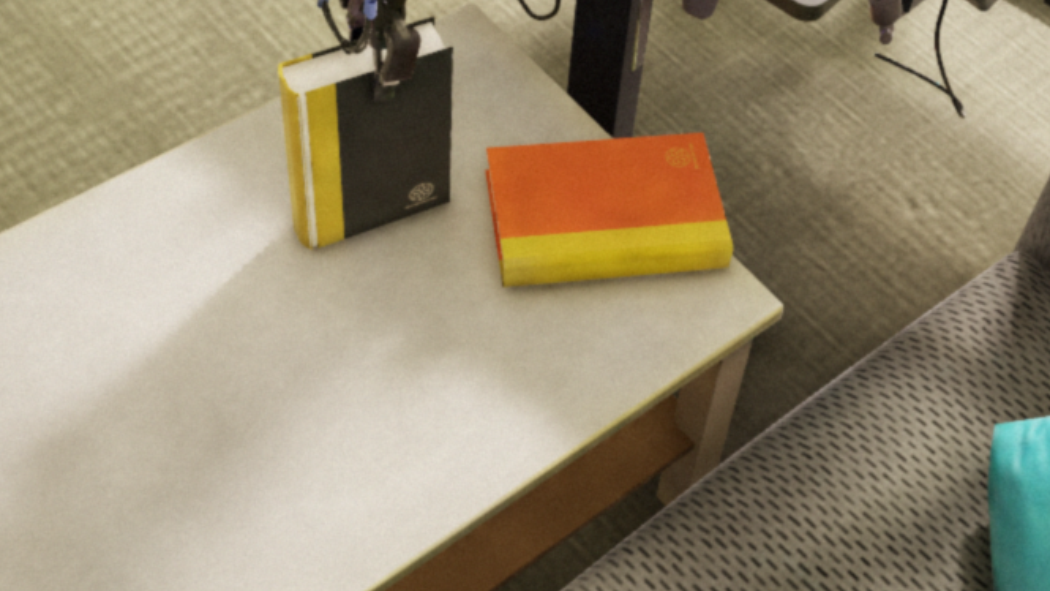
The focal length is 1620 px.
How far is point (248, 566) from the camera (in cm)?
146.0
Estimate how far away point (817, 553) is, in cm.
155.1
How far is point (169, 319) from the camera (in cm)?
161.6
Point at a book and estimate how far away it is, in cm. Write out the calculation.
Location: (329, 98)
Edges: (287, 159), (451, 108)
Size in the image = √((451 − 287)² + (159 − 108)²) = 172 px
Actual size ≈ 16.9 cm
Depth = focal length × actual size ÷ size in the image = 1620 × 16.9 ÷ 172 = 159.2 cm
